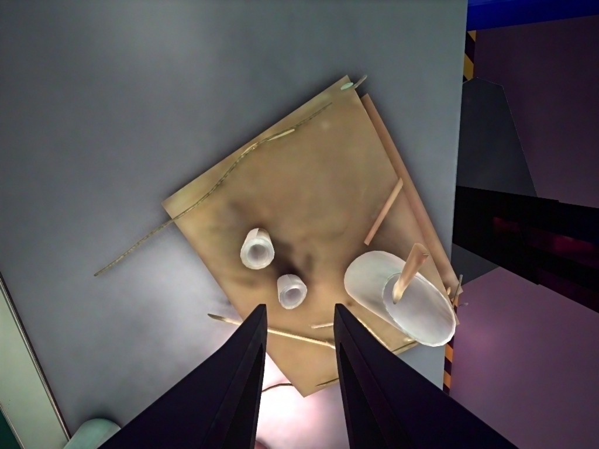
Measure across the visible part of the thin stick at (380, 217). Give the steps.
Real span ≈ 4.3 cm
Edges: (365, 243), (402, 180)
Apparent span = sqrt((402 - 365)^2 + (243 - 180)^2) = 73 px
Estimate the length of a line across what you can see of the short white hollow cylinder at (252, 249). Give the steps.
Real span ≈ 1.5 cm
Edges: (240, 254), (271, 244)
Apparent span = sqrt((271 - 240)^2 + (254 - 244)^2) = 33 px
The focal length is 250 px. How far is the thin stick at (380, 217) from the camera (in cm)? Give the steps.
Depth = focal length * real span / apparent span = 250 * 4.3 / 73 = 14.7 cm
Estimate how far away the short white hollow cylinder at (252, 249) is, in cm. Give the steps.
Depth = focal length * real span / apparent span = 250 * 1.5 / 33 = 11.4 cm
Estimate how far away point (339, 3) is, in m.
0.132
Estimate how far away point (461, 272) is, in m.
0.854
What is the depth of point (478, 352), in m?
1.240
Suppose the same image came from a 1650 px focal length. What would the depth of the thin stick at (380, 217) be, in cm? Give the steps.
Depth = focal length * real span / apparent span = 1650 * 4.3 / 73 = 97.2 cm
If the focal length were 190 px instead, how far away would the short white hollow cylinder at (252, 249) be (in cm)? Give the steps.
Depth = focal length * real span / apparent span = 190 * 1.5 / 33 = 8.6 cm
